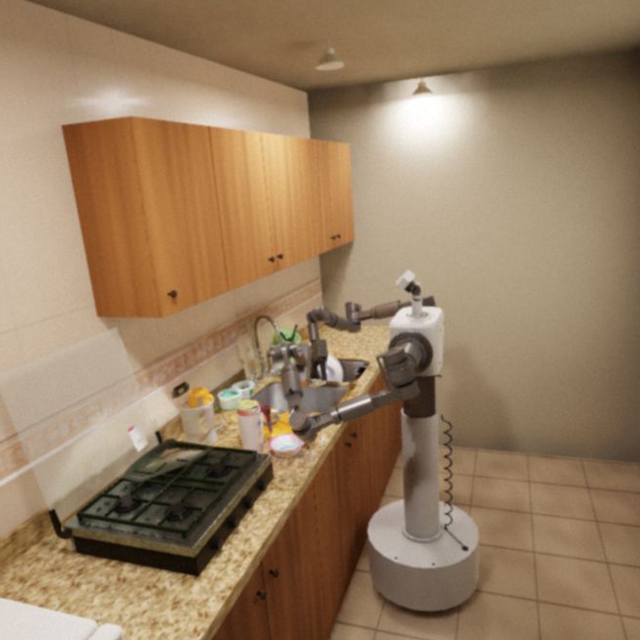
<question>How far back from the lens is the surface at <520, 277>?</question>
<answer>3.29 m.</answer>
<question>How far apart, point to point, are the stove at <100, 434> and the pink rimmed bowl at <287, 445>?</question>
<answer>0.69 m.</answer>
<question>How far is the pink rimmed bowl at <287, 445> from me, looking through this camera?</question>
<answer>2.07 m.</answer>
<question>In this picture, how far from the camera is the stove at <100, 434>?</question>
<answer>1.73 m.</answer>
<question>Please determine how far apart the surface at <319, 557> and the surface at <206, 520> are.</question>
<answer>0.75 m.</answer>
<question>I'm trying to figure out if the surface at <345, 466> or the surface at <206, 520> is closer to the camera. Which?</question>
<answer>The surface at <206, 520>.</answer>
